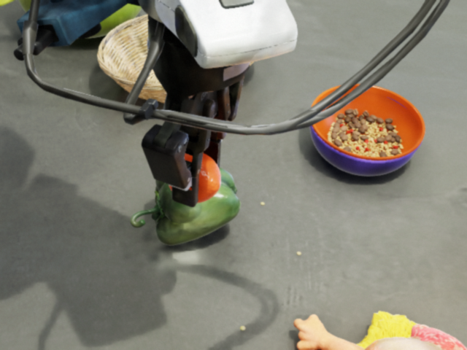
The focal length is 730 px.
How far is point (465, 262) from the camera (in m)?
0.778
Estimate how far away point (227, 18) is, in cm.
43.3
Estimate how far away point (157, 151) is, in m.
0.513
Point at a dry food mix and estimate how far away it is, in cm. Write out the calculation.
Location: (339, 127)
Endpoints: (331, 124), (400, 143)
Size in the image = sqrt((400 - 331)^2 + (143 - 124)^2) = 72 px
Real size: about 8.8 cm
Depth = focal length * real size / size in the image = 730 * 8.8 / 72 = 89.2 cm
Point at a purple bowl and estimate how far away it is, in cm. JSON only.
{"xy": [341, 157], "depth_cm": 82.6}
